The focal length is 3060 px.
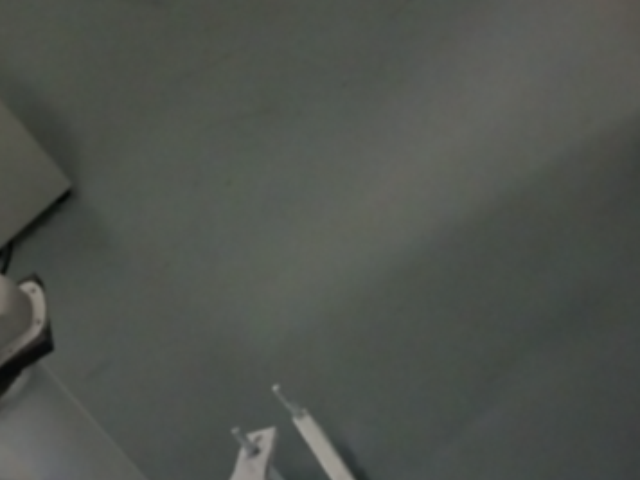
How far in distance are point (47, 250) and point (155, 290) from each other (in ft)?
1.265

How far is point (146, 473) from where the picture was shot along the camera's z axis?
5283 millimetres

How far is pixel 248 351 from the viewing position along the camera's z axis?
17.614 ft

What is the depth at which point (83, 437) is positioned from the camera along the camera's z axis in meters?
4.423

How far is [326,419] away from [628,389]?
59.2 centimetres

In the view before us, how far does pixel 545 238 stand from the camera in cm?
513.4

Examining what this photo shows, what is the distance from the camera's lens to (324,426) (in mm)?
5103

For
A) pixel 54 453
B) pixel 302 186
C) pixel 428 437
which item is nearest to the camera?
pixel 54 453

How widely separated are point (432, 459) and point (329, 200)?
2.632ft

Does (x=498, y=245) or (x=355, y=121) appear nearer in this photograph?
(x=498, y=245)

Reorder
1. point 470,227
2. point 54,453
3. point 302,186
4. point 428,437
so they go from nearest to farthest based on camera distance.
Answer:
1. point 54,453
2. point 428,437
3. point 470,227
4. point 302,186

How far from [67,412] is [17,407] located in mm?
100

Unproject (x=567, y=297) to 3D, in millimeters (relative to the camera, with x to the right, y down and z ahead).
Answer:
(402, 94, 4994)

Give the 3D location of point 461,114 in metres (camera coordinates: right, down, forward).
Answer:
(0.254, -0.227, 5.520)

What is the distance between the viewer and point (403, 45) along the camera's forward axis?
227.56 inches

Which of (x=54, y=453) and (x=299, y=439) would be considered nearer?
(x=54, y=453)

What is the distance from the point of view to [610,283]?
496.0 centimetres

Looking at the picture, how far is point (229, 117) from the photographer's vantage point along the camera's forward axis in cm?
594.1

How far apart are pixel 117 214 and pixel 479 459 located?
132.1 cm

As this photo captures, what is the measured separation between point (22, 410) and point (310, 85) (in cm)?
166.9

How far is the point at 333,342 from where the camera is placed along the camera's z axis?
17.234 feet

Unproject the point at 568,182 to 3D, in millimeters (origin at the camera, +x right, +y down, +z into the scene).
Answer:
(422, -97, 5206)
